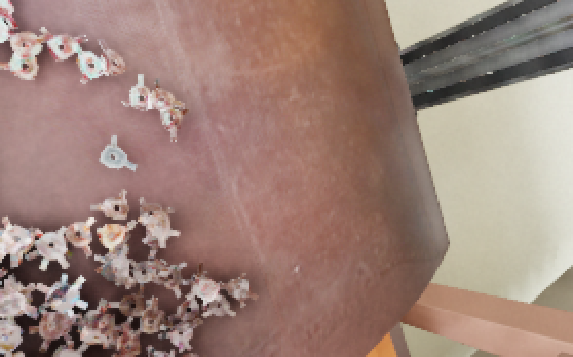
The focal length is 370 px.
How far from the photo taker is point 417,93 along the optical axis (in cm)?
65.7

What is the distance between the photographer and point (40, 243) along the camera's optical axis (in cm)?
11.4

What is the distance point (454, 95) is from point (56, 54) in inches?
22.58

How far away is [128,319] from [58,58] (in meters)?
0.10

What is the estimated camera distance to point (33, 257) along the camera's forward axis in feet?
0.38

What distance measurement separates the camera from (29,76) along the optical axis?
121 millimetres

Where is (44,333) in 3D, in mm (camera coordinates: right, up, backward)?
(-86, -55, -112)

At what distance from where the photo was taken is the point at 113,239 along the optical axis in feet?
0.42

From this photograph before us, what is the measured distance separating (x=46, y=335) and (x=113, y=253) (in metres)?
0.04

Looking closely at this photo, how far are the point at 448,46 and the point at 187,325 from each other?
0.56m

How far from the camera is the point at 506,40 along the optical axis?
53.1cm

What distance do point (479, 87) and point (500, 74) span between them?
28 mm

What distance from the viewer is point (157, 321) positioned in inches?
5.22

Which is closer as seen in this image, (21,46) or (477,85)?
(21,46)

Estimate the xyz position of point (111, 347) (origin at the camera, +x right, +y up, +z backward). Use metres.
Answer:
(-0.067, -0.065, -0.125)

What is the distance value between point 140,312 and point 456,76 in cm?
58.7

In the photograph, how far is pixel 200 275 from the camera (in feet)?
0.49

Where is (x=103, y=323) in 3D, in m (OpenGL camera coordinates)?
(-0.068, -0.054, -0.121)

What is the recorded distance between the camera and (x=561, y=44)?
1.645 feet
